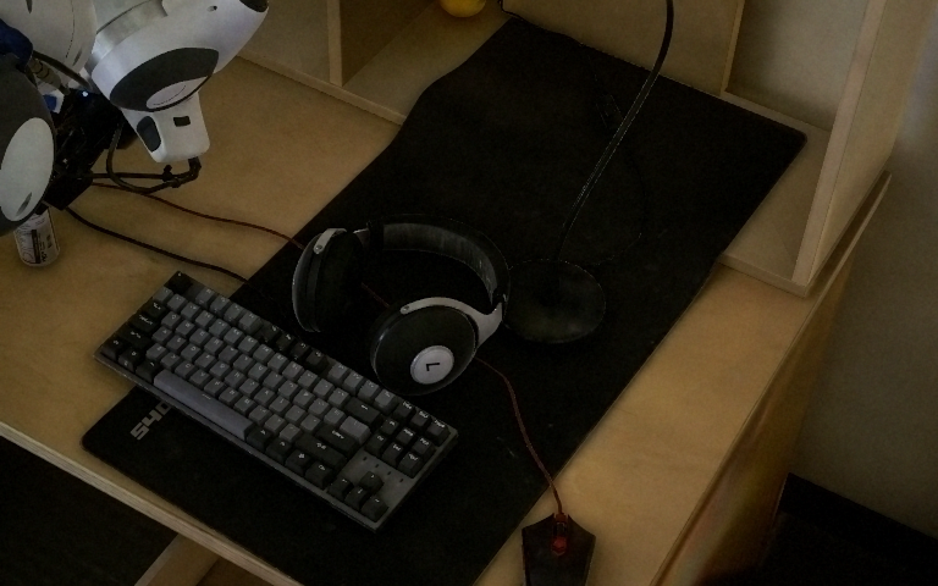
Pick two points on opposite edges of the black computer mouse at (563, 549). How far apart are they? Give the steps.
True span ≈ 6.7 cm
Edges: (521, 549), (594, 549)
Span in pixels = 594 - 521 = 73 px
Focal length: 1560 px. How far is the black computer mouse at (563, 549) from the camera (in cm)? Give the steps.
Distance = focal length × true span / span in pixels = 1560 × 6.7 / 73 = 143.2 cm
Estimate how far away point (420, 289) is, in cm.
166.3
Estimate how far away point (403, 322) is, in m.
1.508
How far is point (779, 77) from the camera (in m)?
1.877
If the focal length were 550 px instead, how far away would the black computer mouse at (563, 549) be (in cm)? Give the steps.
Distance = focal length × true span / span in pixels = 550 × 6.7 / 73 = 50.5 cm
